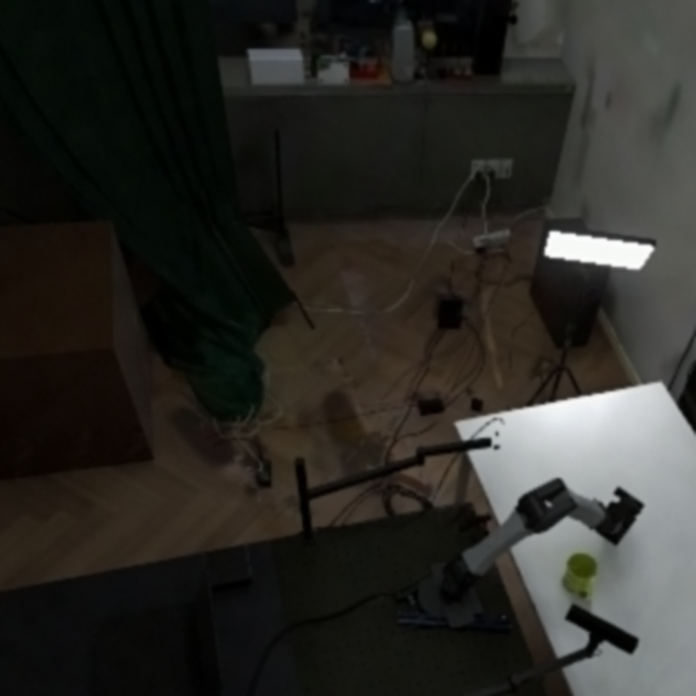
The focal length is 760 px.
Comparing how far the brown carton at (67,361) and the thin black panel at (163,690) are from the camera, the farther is the brown carton.
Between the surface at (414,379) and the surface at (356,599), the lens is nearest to the surface at (356,599).
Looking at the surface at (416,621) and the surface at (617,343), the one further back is the surface at (617,343).
